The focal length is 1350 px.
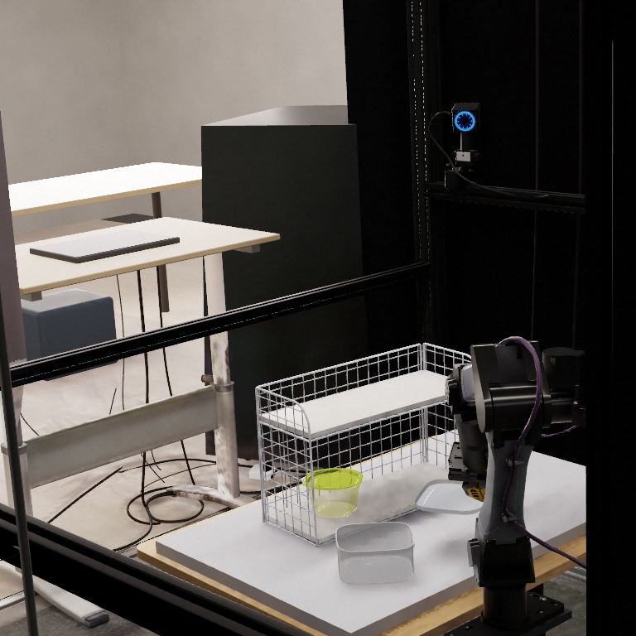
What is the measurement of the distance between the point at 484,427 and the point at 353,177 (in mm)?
2279

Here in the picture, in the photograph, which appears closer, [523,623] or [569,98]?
[523,623]

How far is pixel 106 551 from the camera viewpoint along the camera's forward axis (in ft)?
4.387

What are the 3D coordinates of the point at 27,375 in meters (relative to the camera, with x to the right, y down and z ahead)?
(-0.617, 0.122, 2.863)

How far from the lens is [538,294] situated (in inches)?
137.17

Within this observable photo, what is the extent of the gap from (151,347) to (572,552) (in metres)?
1.180

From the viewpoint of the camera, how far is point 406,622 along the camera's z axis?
2.048 meters

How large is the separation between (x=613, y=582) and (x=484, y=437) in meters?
1.247

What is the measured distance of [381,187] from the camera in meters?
3.651

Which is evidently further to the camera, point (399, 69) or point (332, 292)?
point (399, 69)

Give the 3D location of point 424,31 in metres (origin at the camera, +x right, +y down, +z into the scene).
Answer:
(0.277, -0.748, 3.511)

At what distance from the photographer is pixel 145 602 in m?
1.245

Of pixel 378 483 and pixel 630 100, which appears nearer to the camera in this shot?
pixel 630 100

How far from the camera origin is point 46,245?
146.34 inches

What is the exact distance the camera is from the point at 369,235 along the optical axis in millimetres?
3655

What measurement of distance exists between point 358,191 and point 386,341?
1.678 feet

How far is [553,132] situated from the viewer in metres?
3.356
